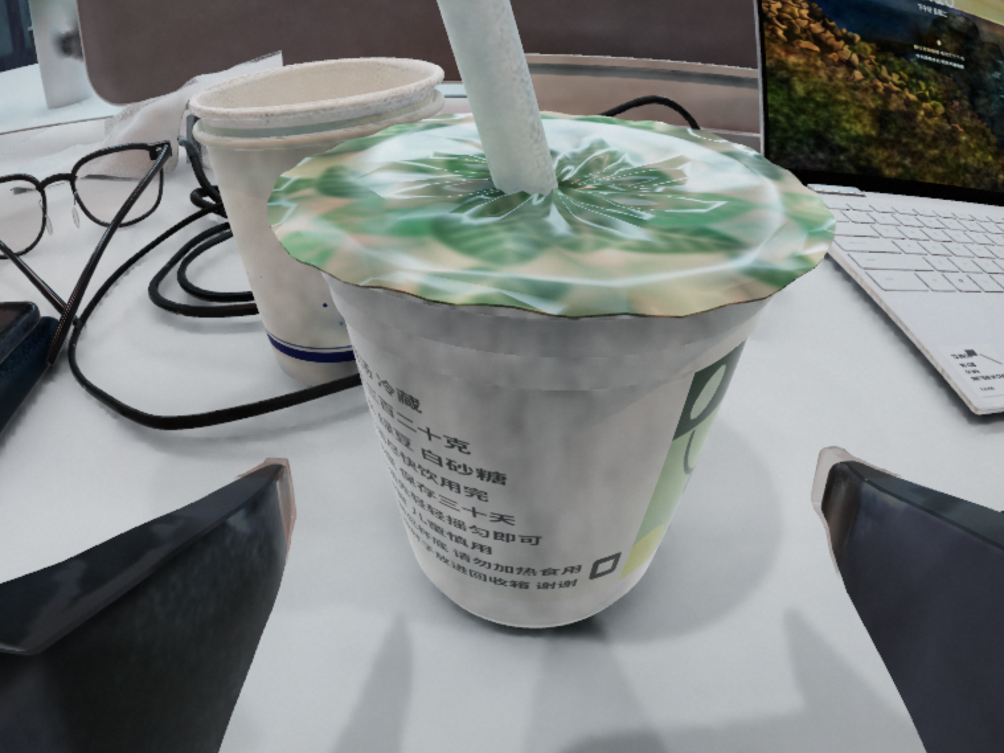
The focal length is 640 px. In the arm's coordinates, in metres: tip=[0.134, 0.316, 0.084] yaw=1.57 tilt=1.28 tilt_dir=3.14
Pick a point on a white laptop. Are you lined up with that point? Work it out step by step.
White laptop: pixel (978, 281)
Going straight down, the gripper lands at: (542, 663)
Offset right in the image ~ 0.235 m
Offset up in the image ~ 0.163 m
Image right, in the arm's axes = (cos(yaw), sin(yaw)) = (cos(1.57), sin(1.57)) = (0.001, 1.000)
Image up, in the arm's axes = (-sin(yaw), cos(yaw)) = (-1.000, 0.001)
Move = offset right * image right + offset up * image up = 0.235 * (0.001, 1.000) + 0.163 * (-1.000, 0.001) = (-0.163, 0.235) m
New position = tip + move = (0.134, 0.316) + (-0.163, 0.235) = (-0.029, 0.551) m
Length of the move = sqrt((-0.163)**2 + 0.235**2) = 0.286 m
Lined up (within 0.02 m)? 0.286 >= 0.02, so no
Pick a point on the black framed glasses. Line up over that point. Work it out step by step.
Black framed glasses: pixel (113, 171)
Going straight down, the gripper lands at: (542, 663)
Offset right in the image ~ -0.223 m
Offset up in the image ~ 0.240 m
Image right, in the arm's axes = (cos(yaw), sin(yaw)) = (cos(1.57), sin(1.57)) = (0.001, 1.000)
Image up, in the arm's axes = (-sin(yaw), cos(yaw)) = (-1.000, 0.001)
Move = offset right * image right + offset up * image up = -0.223 * (0.001, 1.000) + 0.240 * (-1.000, 0.001) = (-0.240, -0.223) m
New position = tip + move = (0.134, 0.316) + (-0.240, -0.223) = (-0.106, 0.093) m
Length of the move = sqrt((-0.240)**2 + (-0.223)**2) = 0.328 m
Already lined up (within 0.02 m)? 0.328 >= 0.02, so no
